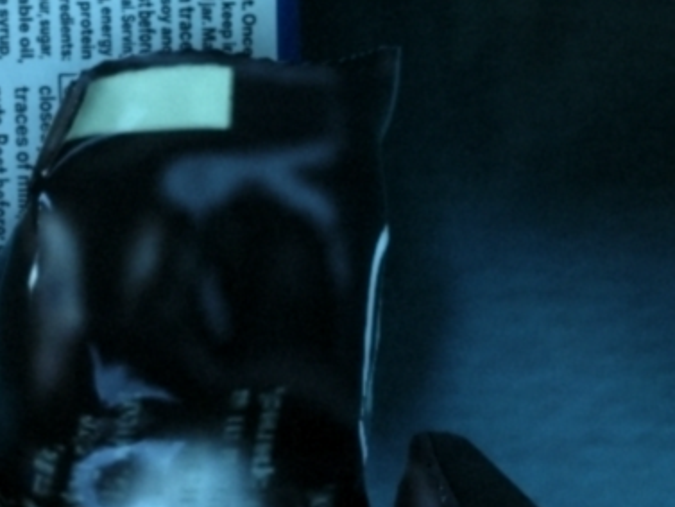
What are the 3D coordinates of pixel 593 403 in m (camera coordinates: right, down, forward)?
(0.029, 0.017, 0.150)

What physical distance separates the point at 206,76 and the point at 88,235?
0.040 ft

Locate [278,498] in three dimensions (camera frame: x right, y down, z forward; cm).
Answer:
(-0.4, 1.6, 8.2)

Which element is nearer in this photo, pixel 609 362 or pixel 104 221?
pixel 104 221

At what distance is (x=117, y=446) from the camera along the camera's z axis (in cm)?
7.9

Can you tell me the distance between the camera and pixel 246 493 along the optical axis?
0.265 ft

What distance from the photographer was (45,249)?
0.249ft

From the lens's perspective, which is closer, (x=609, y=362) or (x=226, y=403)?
(x=226, y=403)

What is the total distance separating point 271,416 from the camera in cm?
8.0

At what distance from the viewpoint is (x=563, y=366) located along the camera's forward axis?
0.490 ft

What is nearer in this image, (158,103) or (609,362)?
(158,103)

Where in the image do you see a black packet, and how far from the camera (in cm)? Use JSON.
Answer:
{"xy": [115, 330], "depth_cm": 7.6}

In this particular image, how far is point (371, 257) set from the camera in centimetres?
8.5

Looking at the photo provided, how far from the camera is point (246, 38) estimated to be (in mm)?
116

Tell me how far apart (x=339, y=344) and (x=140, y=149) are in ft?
0.058

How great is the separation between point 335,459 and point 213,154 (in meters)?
0.021

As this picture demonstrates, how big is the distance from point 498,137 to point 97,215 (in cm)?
7.7

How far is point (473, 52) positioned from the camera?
0.143 meters
